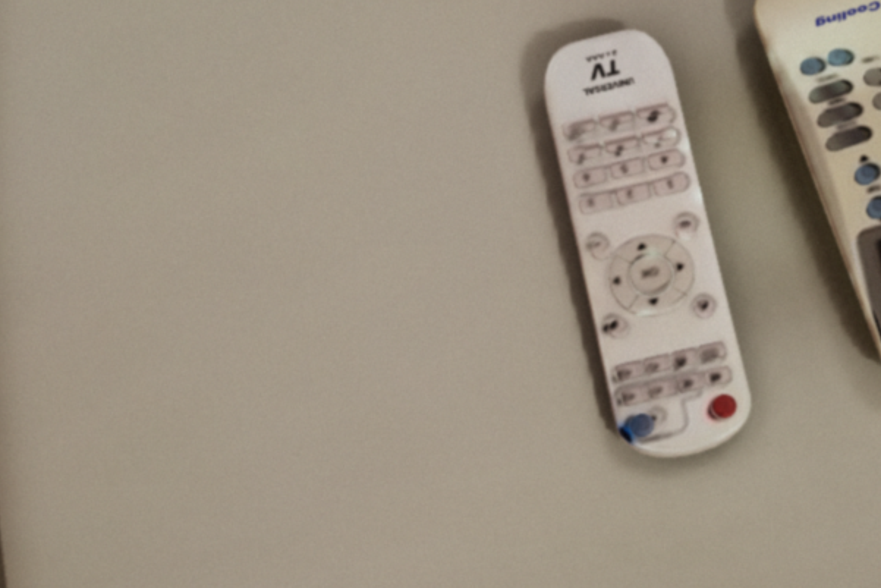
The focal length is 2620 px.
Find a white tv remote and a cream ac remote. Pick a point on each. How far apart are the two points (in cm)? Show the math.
White tv remote: at (607, 175), depth ≈ 88.4 cm
Cream ac remote: at (877, 109), depth ≈ 86.5 cm
Difference across the image ≈ 9.1 cm
Depth difference = 88.4 − 86.5 = 1.9 cm
Straight-line distance = √(difference across the image² + depth difference²) = √(9.1² + 1.9²) = 9.3 cm
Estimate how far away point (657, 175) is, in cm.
88.1
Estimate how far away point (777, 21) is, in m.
0.892
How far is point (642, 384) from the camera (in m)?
0.856
